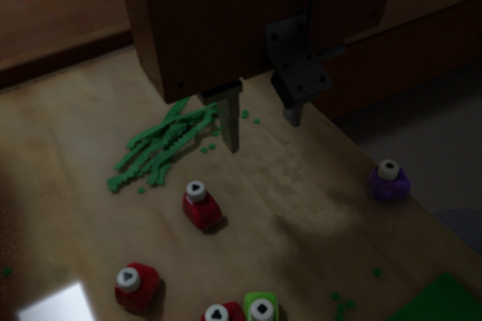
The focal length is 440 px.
The purple craft punch at x=393, y=185 appears at a camera distance of thirty-seven centimetres.
The width of the purple craft punch at x=393, y=185 is three centimetres.
A gripper closing on the red craft punch at x=200, y=216 needs an opening of about four centimetres.
